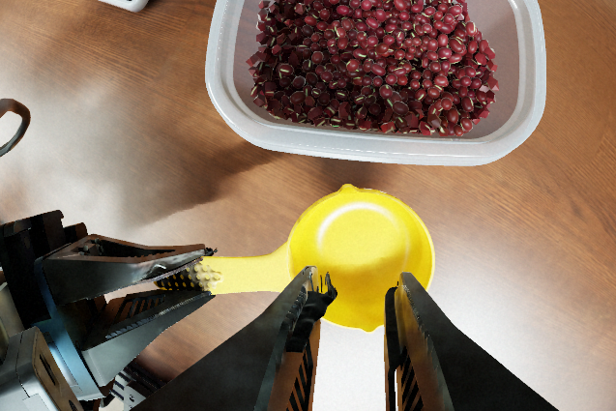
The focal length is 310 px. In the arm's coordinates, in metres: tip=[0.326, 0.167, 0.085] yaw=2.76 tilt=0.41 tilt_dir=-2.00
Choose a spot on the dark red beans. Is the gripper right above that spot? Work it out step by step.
Dark red beans: at (285, 8)
Spot straight below the gripper: (354, 239)
Gap right in the image ≈ -0.043 m
Gap up in the image ≈ 0.124 m
Image right, in the arm's axes = (cos(yaw), sin(yaw)) = (cos(2.76), sin(2.76)) = (-0.928, 0.372)
Image up, in the arm's axes = (-sin(yaw), cos(yaw)) = (-0.372, -0.928)
Move = gap right · image right + gap up · image up = -0.043 · (-0.928, 0.372) + 0.124 · (-0.372, -0.928) = (-0.006, -0.131) m
New position = tip + move = (0.326, 0.167) + (-0.006, -0.131) = (0.320, 0.036) m
Distance to move = √((-0.006)² + (-0.131)²) = 0.131 m
Lined up (within 0.02 m)? 0.131 ≥ 0.02, so no
